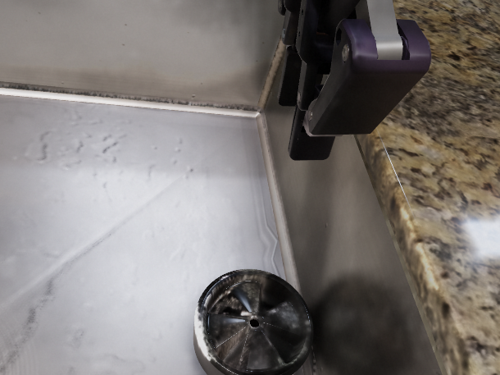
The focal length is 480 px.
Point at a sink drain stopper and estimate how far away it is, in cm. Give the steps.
Location: (266, 298)
Endpoints: (194, 322), (312, 322)
Size in the image = 312 - 194 = 118 px
True size ≈ 8.1 cm
Distance = focal length · true size / size in the image = 480 · 8.1 / 118 = 32.9 cm
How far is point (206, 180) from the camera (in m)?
0.435
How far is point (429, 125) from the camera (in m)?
0.294
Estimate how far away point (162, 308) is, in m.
0.347
